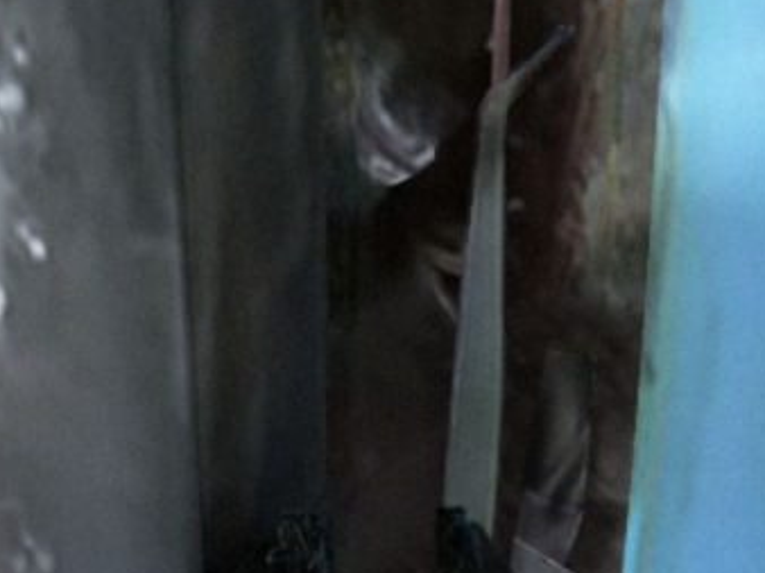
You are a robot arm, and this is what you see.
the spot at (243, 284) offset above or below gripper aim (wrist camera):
3.1 centimeters up
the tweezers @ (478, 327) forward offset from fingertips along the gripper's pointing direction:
5.5 centimeters
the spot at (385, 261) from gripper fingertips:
7.4 centimeters
